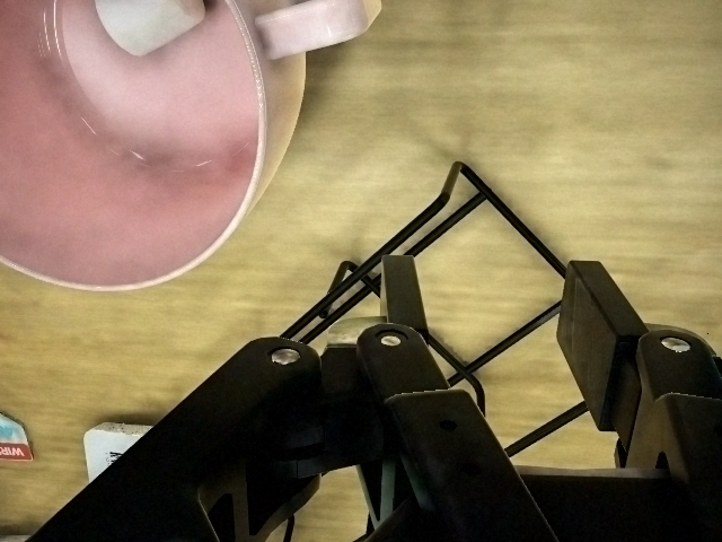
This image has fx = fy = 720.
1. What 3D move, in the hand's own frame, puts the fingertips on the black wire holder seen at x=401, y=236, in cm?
1.7 cm to the left; 1.7 cm down; 7.9 cm forward
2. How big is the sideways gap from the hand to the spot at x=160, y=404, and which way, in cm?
13.5 cm to the left
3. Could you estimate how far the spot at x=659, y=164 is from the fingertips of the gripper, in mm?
143 mm
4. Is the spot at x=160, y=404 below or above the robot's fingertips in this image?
below
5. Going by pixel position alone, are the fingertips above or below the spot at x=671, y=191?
below
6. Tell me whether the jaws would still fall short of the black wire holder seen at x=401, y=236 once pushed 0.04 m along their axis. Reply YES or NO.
YES
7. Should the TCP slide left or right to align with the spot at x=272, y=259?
left
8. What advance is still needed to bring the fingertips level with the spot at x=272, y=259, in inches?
5.6 in
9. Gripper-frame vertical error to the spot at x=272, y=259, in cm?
5.4 cm down
